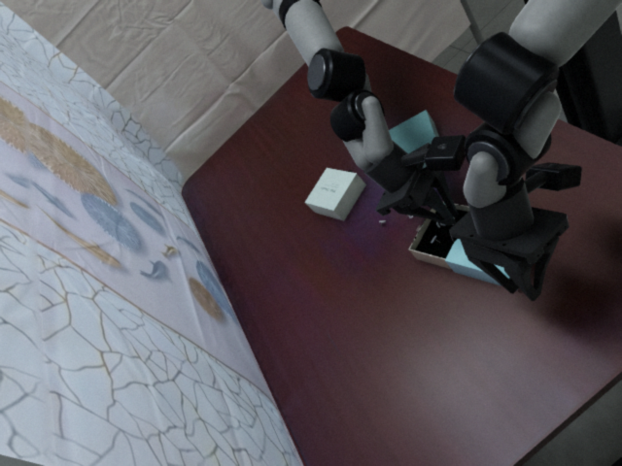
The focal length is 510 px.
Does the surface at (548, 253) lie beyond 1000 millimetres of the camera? No
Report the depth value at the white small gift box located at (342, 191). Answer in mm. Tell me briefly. The white small gift box located at (342, 191) sits about 887 millimetres away.
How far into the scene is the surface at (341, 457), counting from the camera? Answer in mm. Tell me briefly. It's roughly 665 millimetres from the lens.
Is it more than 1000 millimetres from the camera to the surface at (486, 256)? No
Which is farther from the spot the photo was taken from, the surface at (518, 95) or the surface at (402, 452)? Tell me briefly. The surface at (402, 452) is further away.
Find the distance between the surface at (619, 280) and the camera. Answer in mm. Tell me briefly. It's 581 millimetres away.
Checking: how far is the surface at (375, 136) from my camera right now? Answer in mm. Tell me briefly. I'd say 643 millimetres.
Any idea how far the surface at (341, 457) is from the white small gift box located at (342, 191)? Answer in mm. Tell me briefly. Looks like 430 millimetres.
